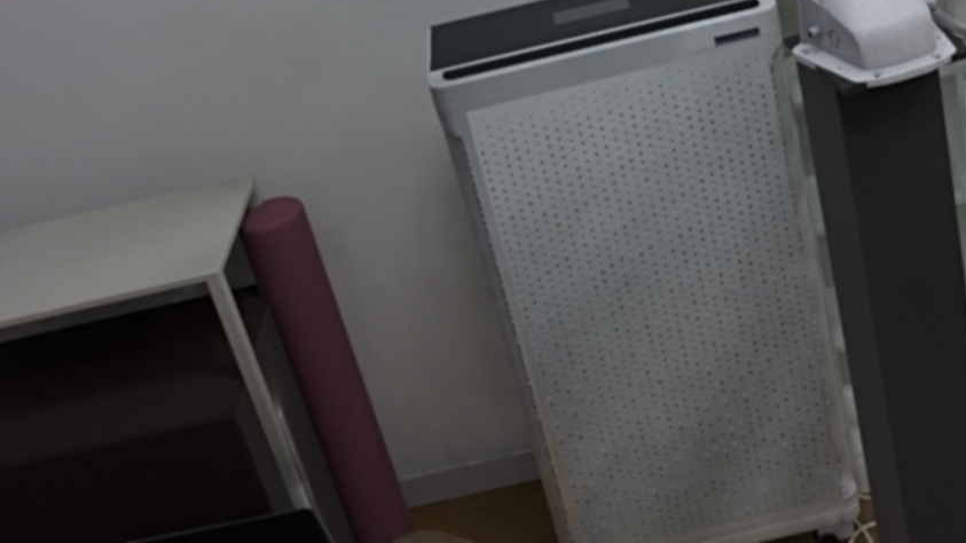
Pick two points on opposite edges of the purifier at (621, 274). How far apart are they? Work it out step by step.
Physical span: about 52.4 cm
Endpoints: (490, 297), (813, 243)
Span in the image = sqrt((813 - 490)^2 + (297 - 243)^2) = 327 px
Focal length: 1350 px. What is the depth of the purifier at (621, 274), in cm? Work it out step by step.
Distance from the camera = focal length * physical span / span in the image = 1350 * 52.4 / 327 = 216.3 cm
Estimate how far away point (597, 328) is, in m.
2.17
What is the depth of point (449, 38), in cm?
215.8
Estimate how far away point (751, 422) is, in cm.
226.7
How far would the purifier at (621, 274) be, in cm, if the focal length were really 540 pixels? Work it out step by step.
Distance from the camera = focal length * physical span / span in the image = 540 * 52.4 / 327 = 86.5 cm
